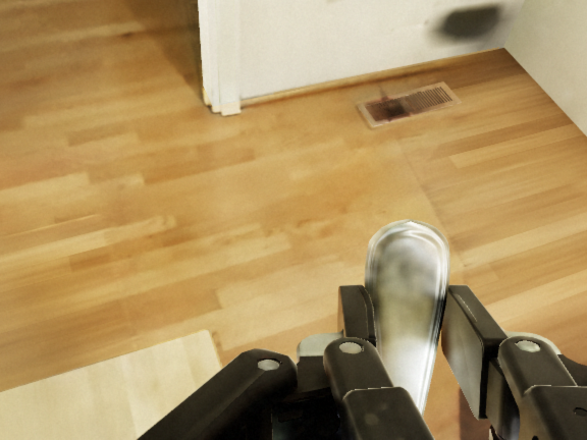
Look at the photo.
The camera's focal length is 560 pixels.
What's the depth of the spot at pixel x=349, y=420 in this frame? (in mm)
I'd estimate 98 mm.
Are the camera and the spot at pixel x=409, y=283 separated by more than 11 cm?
Yes.
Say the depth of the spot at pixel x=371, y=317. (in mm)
The camera is 143 mm from the spot at pixel x=371, y=317.
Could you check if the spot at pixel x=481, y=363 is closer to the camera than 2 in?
No.
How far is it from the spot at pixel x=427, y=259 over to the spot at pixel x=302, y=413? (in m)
0.062 m
